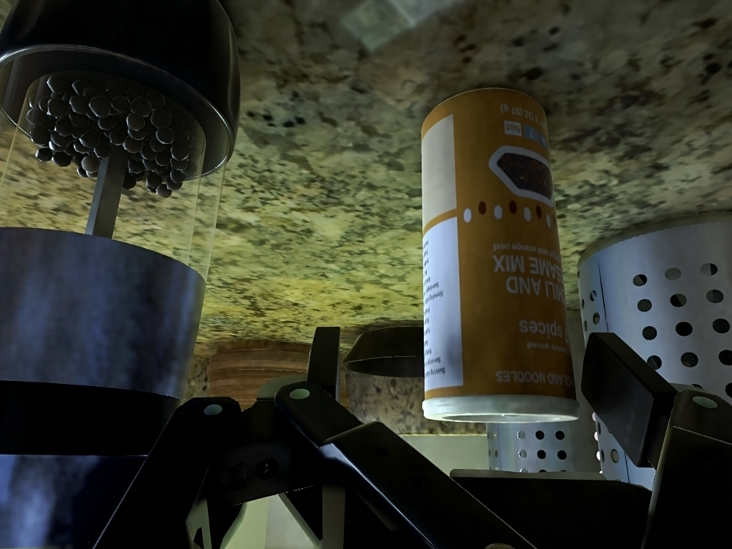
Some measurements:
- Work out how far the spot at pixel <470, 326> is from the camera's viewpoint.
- 6 inches
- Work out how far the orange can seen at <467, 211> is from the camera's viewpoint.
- 6 inches
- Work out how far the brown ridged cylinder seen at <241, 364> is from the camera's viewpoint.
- 23 inches
